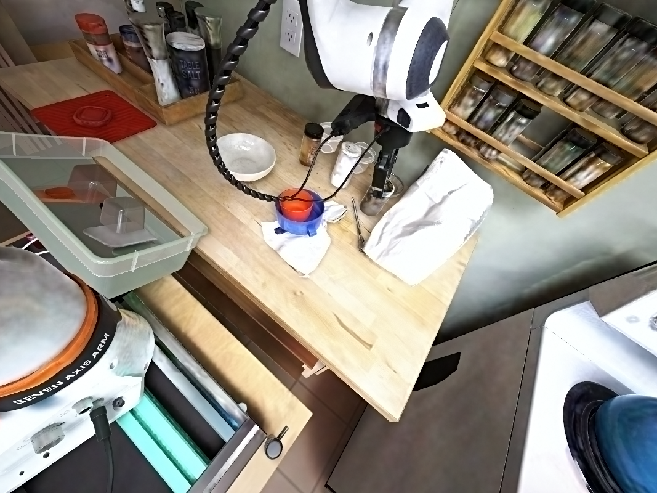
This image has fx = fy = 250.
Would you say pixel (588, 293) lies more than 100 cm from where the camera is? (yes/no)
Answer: no
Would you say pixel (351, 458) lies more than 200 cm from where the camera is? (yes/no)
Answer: no
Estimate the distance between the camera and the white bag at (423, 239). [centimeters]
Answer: about 49.7 cm
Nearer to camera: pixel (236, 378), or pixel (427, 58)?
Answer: pixel (427, 58)
